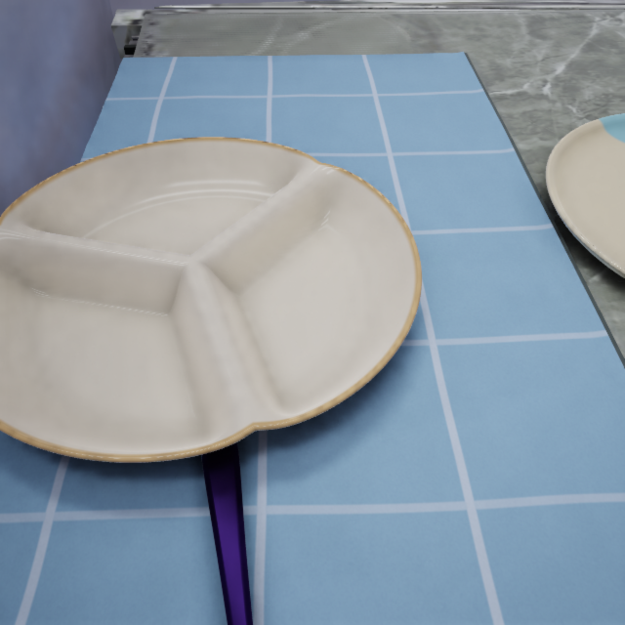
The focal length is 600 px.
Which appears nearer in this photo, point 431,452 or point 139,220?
point 431,452

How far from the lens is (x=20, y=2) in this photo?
14.61 inches

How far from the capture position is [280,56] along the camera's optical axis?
506mm

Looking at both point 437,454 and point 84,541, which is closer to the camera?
point 84,541

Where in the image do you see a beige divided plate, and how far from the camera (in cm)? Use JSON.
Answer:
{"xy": [217, 257], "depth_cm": 29.2}

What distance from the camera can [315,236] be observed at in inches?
13.21

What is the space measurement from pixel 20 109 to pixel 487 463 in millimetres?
332

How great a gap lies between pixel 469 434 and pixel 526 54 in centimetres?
39.7

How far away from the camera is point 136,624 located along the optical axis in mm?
205

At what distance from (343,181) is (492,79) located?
22.6 centimetres

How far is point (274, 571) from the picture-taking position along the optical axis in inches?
8.53

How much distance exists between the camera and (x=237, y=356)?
0.247m

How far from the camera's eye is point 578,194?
14.53 inches

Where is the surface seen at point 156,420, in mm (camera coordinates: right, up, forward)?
(-66, -45, 252)

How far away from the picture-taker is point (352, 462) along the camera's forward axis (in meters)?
0.247

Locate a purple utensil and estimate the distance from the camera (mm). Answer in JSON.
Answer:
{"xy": [222, 516], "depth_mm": 224}

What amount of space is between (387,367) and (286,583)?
107mm

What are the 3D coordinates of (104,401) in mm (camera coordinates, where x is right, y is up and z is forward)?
(-90, -39, 258)

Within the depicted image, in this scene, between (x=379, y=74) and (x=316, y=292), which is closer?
(x=316, y=292)
